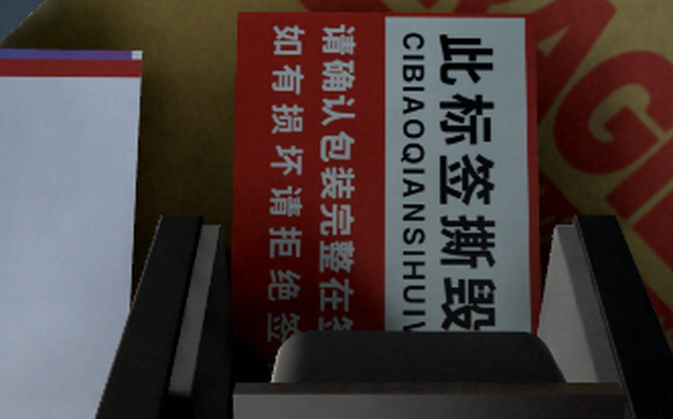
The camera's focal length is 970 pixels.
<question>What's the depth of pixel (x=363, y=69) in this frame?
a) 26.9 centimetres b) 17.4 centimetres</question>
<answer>b)</answer>
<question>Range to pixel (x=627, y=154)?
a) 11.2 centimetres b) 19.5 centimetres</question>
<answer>b)</answer>
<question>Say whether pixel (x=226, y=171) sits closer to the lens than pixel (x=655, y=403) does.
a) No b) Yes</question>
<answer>a)</answer>
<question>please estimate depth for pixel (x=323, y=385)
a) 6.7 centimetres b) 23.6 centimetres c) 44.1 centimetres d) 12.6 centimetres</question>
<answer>a)</answer>
